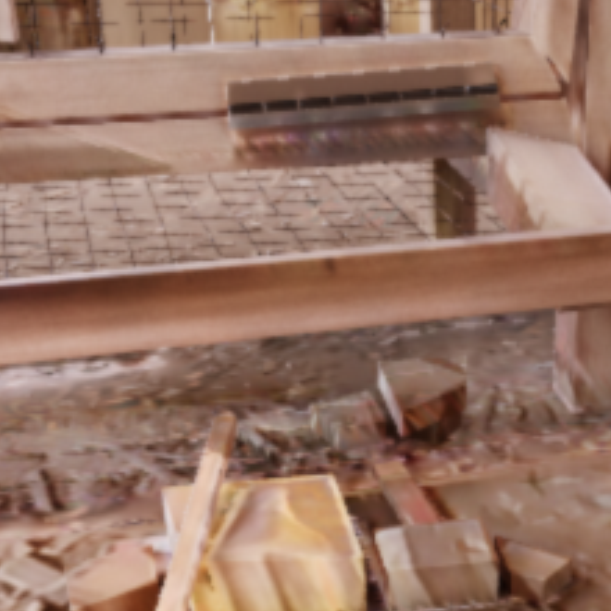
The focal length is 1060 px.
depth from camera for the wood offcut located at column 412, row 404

43.3 centimeters.

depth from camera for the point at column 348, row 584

33.8 centimeters.

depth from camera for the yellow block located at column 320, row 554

33.8 centimeters.

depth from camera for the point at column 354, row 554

33.6 centimeters.

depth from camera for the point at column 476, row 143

41.2 centimeters.

